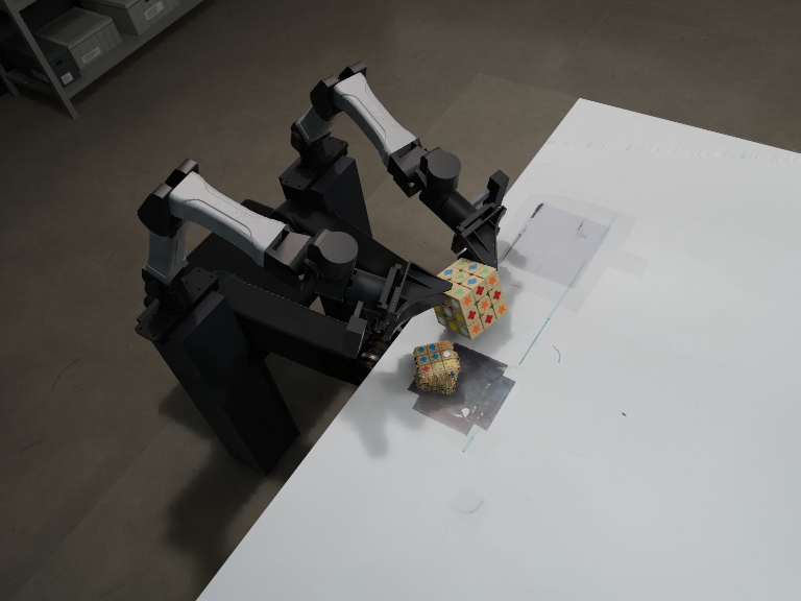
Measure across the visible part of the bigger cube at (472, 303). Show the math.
Physical size ≈ 12.4 cm
Opposite edges: (445, 269), (490, 325)
Size in pixels = √((490 - 445)² + (325 - 269)²) = 72 px
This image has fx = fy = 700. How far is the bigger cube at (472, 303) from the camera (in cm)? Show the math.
Distance = focal length · physical size / size in pixels = 700 · 12.4 / 72 = 120.6 cm
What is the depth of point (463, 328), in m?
1.170
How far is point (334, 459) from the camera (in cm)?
112.0
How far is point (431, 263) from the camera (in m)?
2.378
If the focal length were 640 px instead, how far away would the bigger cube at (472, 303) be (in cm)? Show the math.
Distance = focal length · physical size / size in pixels = 640 · 12.4 / 72 = 110.2 cm
